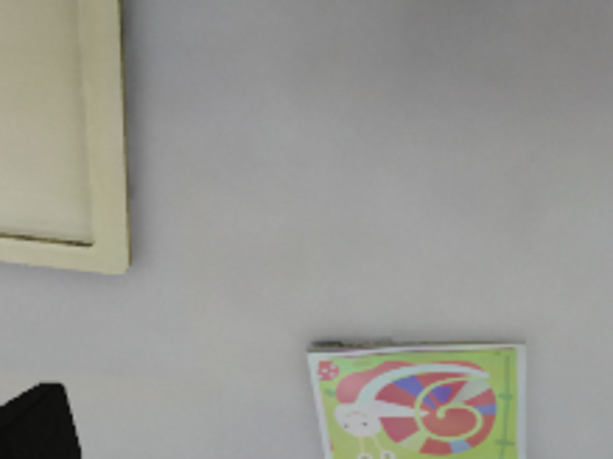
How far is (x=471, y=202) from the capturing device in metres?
0.25

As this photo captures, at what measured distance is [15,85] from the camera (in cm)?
24.6

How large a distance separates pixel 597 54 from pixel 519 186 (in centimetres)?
4.3

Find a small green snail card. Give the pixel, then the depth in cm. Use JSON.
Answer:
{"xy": [474, 390], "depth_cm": 28.5}

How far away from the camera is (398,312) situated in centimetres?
27.4

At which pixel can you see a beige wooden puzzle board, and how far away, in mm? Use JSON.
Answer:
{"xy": [12, 116], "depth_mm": 251}

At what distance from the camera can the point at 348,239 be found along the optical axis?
0.860 ft

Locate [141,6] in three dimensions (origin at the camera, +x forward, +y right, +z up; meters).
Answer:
(0.233, -0.043, 0.058)

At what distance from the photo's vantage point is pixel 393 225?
258 mm

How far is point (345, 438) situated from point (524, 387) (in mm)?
63

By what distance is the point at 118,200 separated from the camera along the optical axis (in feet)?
0.85

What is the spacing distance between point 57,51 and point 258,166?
0.202 feet

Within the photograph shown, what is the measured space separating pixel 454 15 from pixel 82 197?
11.9 centimetres

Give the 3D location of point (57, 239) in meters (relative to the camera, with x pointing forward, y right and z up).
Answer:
(0.271, -0.074, -0.003)

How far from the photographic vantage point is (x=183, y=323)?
0.938 ft

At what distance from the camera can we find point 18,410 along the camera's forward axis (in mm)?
106
